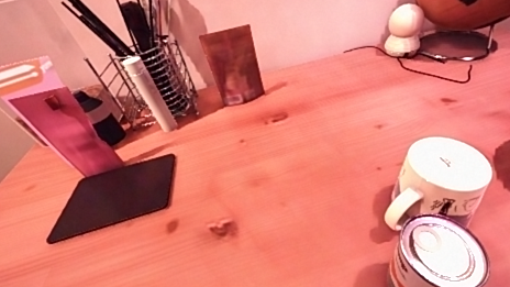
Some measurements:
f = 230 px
the brown packet seen at <239, 89> measured length:
15.5 cm
the brown packet seen at <239, 89> span across:
9.4 cm
the pink bag seen at <59, 109> breadth:
7.5 cm
3D distance between the thin black slab seen at <117, 191> and the pink bag seen at <59, 109>:
14.2 cm
